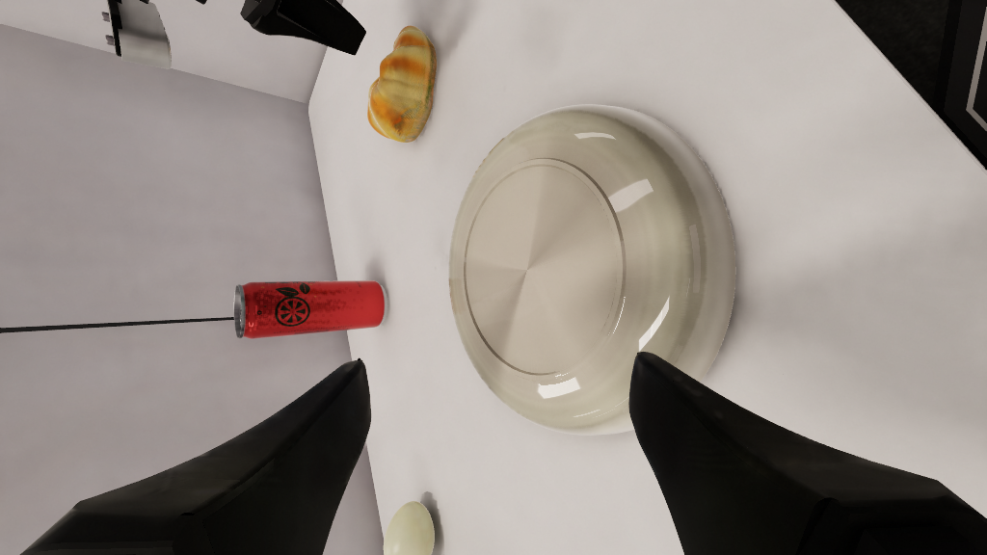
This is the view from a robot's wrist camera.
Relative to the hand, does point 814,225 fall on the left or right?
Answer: Right
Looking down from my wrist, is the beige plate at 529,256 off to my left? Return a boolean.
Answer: False
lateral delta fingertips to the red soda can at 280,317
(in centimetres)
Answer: Left by 21.2 cm
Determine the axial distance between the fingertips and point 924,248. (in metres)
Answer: 0.027 m
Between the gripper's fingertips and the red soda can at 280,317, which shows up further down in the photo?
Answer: The gripper's fingertips
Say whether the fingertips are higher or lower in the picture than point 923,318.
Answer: Lower
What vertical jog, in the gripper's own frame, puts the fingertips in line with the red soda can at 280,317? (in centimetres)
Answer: Down by 9.5 cm
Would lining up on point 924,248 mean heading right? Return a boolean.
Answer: True
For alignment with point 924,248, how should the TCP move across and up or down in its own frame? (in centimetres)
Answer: Right by 15.0 cm / up by 3.7 cm
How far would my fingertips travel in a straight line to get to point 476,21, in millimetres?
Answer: 324 mm
